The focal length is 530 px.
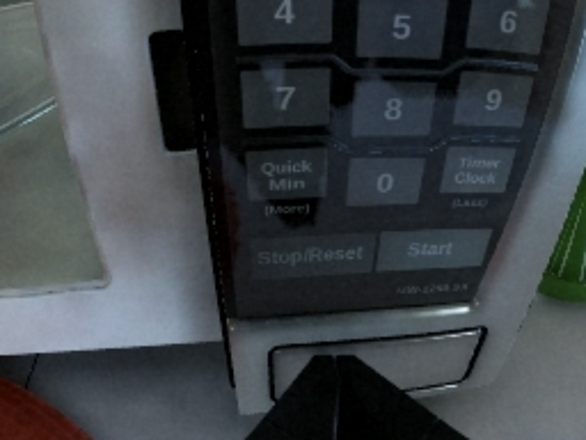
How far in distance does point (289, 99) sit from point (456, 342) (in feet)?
0.288

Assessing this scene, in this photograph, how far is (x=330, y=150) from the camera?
0.105 metres

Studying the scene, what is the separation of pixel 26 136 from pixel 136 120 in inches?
6.10

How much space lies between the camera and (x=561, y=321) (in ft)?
0.743

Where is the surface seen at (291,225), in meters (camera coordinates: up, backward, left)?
(-0.001, -0.116, 0.000)

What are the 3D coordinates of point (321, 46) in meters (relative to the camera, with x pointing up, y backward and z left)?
(0.031, -0.092, -0.005)

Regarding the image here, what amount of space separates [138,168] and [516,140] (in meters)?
0.093

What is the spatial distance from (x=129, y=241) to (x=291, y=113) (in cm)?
7.3

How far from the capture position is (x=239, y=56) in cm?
9.2

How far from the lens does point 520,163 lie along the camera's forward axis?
0.364 ft

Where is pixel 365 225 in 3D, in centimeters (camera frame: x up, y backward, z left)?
(-0.1, -11.8, -1.6)

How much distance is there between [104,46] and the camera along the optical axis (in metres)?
0.114

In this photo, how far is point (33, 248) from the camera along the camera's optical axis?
0.179 m

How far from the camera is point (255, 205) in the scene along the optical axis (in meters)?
0.112

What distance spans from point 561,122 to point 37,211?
0.187 metres

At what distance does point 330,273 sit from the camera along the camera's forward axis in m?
0.126

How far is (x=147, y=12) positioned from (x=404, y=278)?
0.088 metres

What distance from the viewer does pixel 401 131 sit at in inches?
4.10
